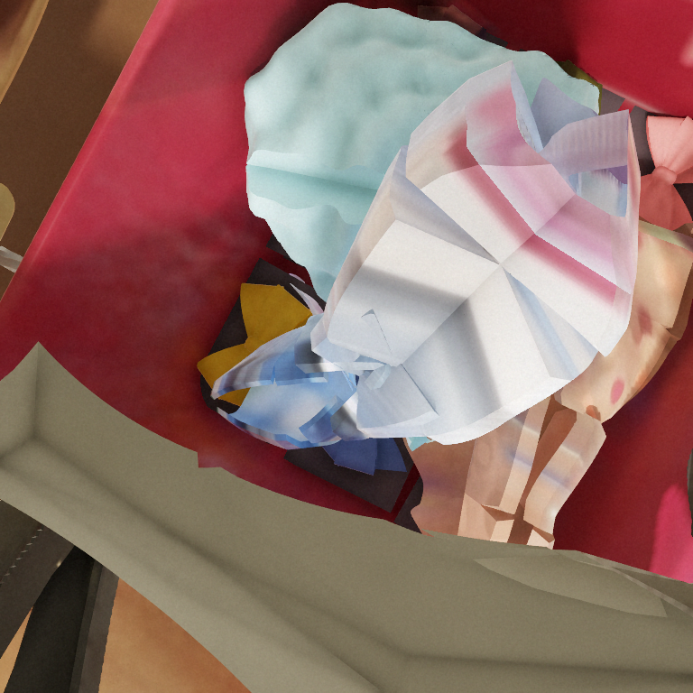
I'd like the distance from the camera to the crumpled patterned cloth at (507, 229). In inches, please.
10 inches
I'd like to know which is nearer the camera: pixel (447, 243) or pixel (31, 379).
pixel (31, 379)
hey which is further back, pixel (381, 308) or pixel (322, 141)
pixel (322, 141)
Give an estimate of the distance between pixel (333, 107) and the crumpled patterned cloth at (507, 229). In inches, please.
5 inches
Pixel (428, 371) is how far from the camera (inches)?
11 inches
